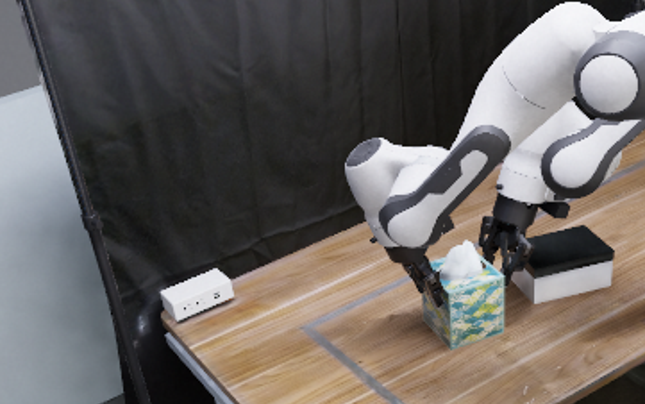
Report the point-to-point distance between the tissue box near [474, 295] and the white power socket box near [179, 299].
Options: 0.61m | 1.03m
Answer: 0.61m
Report the point-to-point distance between the black lid near [565, 251] and the point at [258, 104].
Options: 2.03m | 0.68m | 1.41m | 0.98m
Answer: 0.68m
Report the point-to-point distance between the point at [338, 22] and the point at [629, 186].
Options: 1.17m | 2.52m | 1.71m | 0.80m
Answer: 0.80m
Report the point-to-point distance between the point at [588, 167] and the point at [333, 331].
Options: 0.58m | 0.24m | 0.37m
Answer: 0.58m
Report the point-to-point distance between the point at [535, 9] and the point at [440, 385].
Options: 1.06m | 2.03m | 3.87m | 0.56m
Answer: 1.06m
Could you figure out which of the black lid near [565, 251] and the point at [535, 9] is farther away?
Options: the black lid near [565, 251] | the point at [535, 9]
Answer: the point at [535, 9]
Can you tell me whether the point at [338, 22] or the point at [440, 385] is closer to the camera?
Options: the point at [338, 22] | the point at [440, 385]
Answer: the point at [440, 385]
